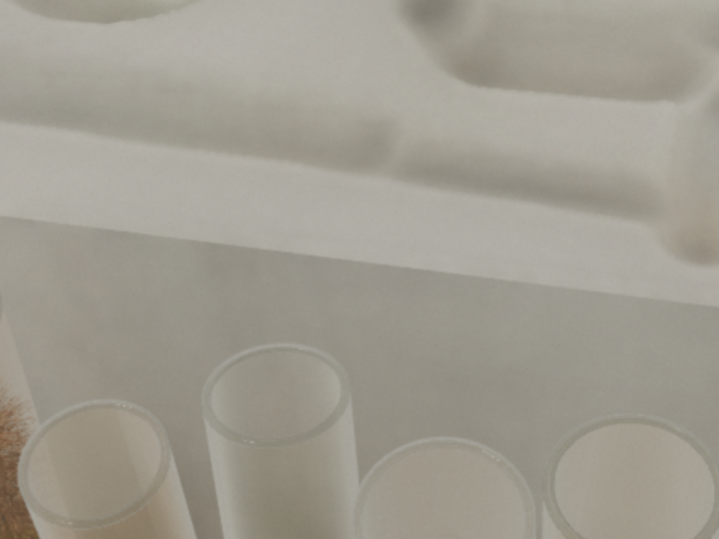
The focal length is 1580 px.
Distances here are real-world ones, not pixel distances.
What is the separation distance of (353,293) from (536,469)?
0.07 meters

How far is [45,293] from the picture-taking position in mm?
384

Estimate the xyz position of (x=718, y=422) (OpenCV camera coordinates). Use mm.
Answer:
(81, 35, 359)

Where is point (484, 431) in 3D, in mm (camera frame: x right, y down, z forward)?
(30, 39, 384)

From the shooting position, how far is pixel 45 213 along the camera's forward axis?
1.190 ft

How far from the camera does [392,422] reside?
390 mm

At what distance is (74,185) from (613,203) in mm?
124

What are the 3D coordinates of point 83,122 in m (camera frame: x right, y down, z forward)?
(-0.070, -0.037, 0.397)

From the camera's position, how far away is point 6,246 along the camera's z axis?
0.37m

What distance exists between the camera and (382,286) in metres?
0.35

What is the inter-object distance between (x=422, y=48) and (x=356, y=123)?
0.090 ft

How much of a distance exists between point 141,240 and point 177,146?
0.04 m

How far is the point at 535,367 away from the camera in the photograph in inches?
14.17

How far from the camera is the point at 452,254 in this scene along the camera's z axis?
344 mm

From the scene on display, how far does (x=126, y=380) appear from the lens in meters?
0.40

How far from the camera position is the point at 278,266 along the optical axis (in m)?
0.35
